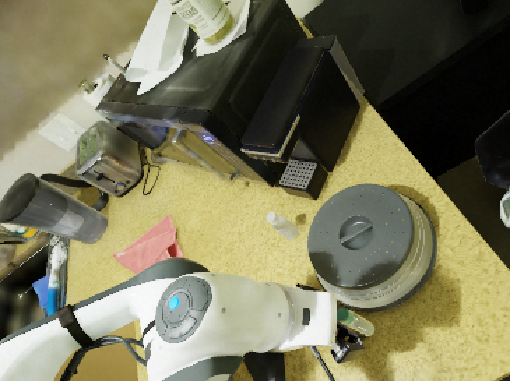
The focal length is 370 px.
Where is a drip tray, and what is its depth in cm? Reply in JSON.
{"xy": [299, 177], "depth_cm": 87.5}
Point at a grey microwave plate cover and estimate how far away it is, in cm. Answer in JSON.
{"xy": [348, 228], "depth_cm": 73.5}
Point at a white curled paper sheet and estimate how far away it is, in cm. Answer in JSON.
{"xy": [164, 59], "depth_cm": 95.2}
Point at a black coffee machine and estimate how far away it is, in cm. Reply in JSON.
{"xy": [322, 90], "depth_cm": 81.4}
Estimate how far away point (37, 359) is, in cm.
42.3
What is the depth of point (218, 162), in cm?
95.9
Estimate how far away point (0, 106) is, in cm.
120.8
